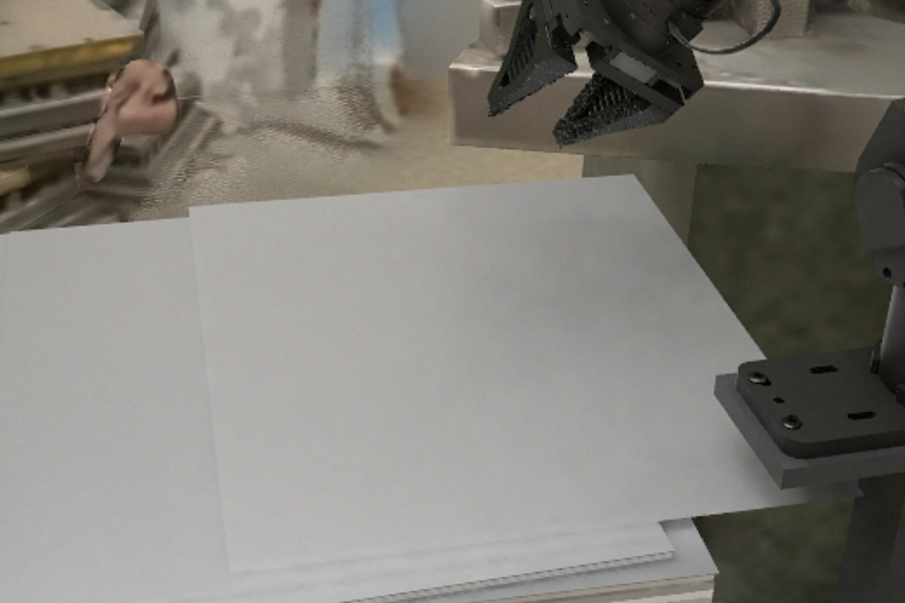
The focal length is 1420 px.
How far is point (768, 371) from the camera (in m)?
0.732
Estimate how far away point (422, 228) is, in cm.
96.9
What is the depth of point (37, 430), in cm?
76.4
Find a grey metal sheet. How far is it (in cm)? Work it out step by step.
Location: (436, 393)
Edges: (208, 390), (742, 324)
Size in pixels = sqrt((742 - 208)**2 + (390 - 324)**2) = 538 px
Physical size ~ 32.4 cm
Depth = focal length * physical size / size in pixels = 1420 * 32.4 / 538 = 85.5 cm
